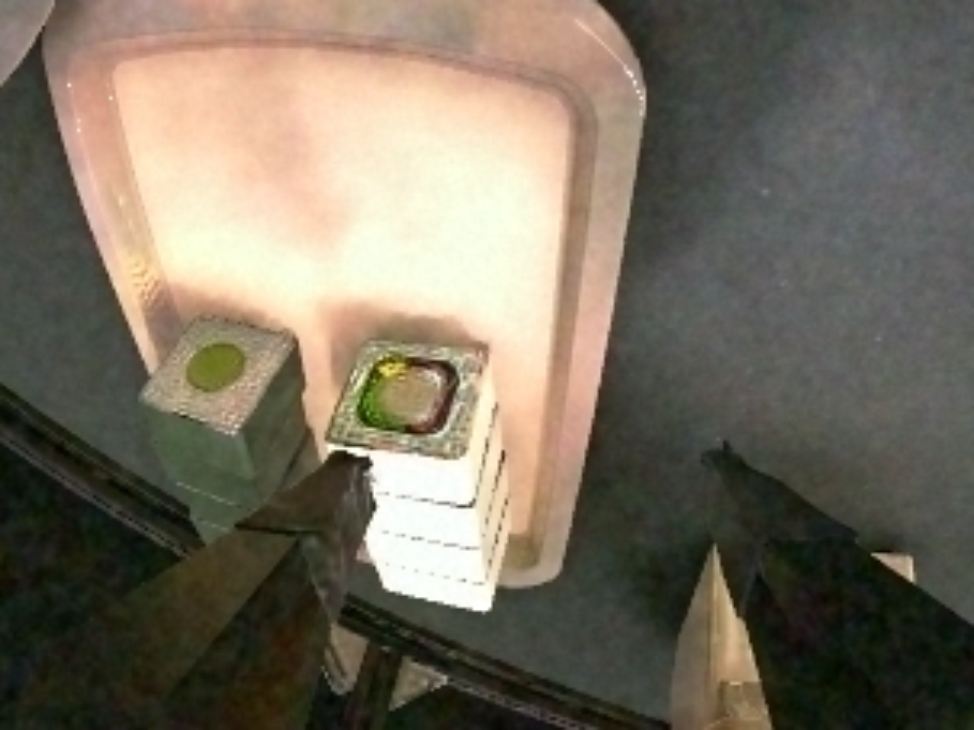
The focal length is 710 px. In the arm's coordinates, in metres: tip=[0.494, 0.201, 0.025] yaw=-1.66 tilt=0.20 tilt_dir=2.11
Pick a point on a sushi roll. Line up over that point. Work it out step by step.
Sushi roll: at (200, 410)
Going straight down, the gripper lands at: (569, 319)
Offset right in the image ~ -0.095 m
Offset up in the image ~ -0.022 m
Image right, in the arm's axes = (cos(yaw), sin(yaw)) = (cos(-1.66), sin(-1.66)) = (-0.089, -0.996)
Image up, in the arm's axes = (-sin(yaw), cos(yaw)) = (0.996, -0.089)
Move = offset right * image right + offset up * image up = -0.095 * (-0.089, -0.996) + (-0.022) * (0.996, -0.089) = (-0.013, 0.097) m
New position = tip + move = (0.494, 0.201) + (-0.013, 0.097) = (0.481, 0.298) m
Distance to move = sqrt((-0.013)**2 + 0.097**2) = 0.098 m
Already lined up (within 0.02 m)? 0.098 >= 0.02, so no
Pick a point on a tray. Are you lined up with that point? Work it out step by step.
Tray: at (403, 127)
Going straight down, the gripper lands at: (569, 319)
Offset right in the image ~ -0.038 m
Offset up in the image ~ 0.043 m
Image right, in the arm's axes = (cos(yaw), sin(yaw)) = (cos(-1.66), sin(-1.66)) = (-0.089, -0.996)
Image up, in the arm's axes = (-sin(yaw), cos(yaw)) = (0.996, -0.089)
Move = offset right * image right + offset up * image up = -0.038 * (-0.089, -0.996) + 0.043 * (0.996, -0.089) = (0.046, 0.034) m
New position = tip + move = (0.494, 0.201) + (0.046, 0.034) = (0.540, 0.235) m
Distance to move = sqrt(0.046**2 + 0.034**2) = 0.057 m
Lined up (within 0.02 m)? 0.057 >= 0.02, so no
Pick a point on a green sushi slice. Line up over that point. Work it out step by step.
Green sushi slice: at (255, 487)
Going straight down, the gripper lands at: (569, 319)
Offset right in the image ~ -0.088 m
Offset up in the image ~ -0.052 m
Image right, in the arm's axes = (cos(yaw), sin(yaw)) = (cos(-1.66), sin(-1.66)) = (-0.089, -0.996)
Image up, in the arm's axes = (-sin(yaw), cos(yaw)) = (0.996, -0.089)
Move = offset right * image right + offset up * image up = -0.088 * (-0.089, -0.996) + (-0.052) * (0.996, -0.089) = (-0.044, 0.092) m
New position = tip + move = (0.494, 0.201) + (-0.044, 0.092) = (0.450, 0.293) m
Distance to move = sqrt((-0.044)**2 + 0.092**2) = 0.102 m
Already lined up (within 0.02 m)? 0.102 >= 0.02, so no
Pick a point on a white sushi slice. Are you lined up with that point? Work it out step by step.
White sushi slice: at (441, 519)
Going straight down, the gripper lands at: (569, 319)
Offset right in the image ~ -0.029 m
Offset up in the image ~ -0.049 m
Image right, in the arm's axes = (cos(yaw), sin(yaw)) = (cos(-1.66), sin(-1.66)) = (-0.089, -0.996)
Image up, in the arm's axes = (-sin(yaw), cos(yaw)) = (0.996, -0.089)
Move = offset right * image right + offset up * image up = -0.029 * (-0.089, -0.996) + (-0.049) * (0.996, -0.089) = (-0.046, 0.033) m
New position = tip + move = (0.494, 0.201) + (-0.046, 0.033) = (0.448, 0.234) m
Distance to move = sqrt((-0.046)**2 + 0.033**2) = 0.057 m
Lined up (within 0.02 m)? 0.057 >= 0.02, so no
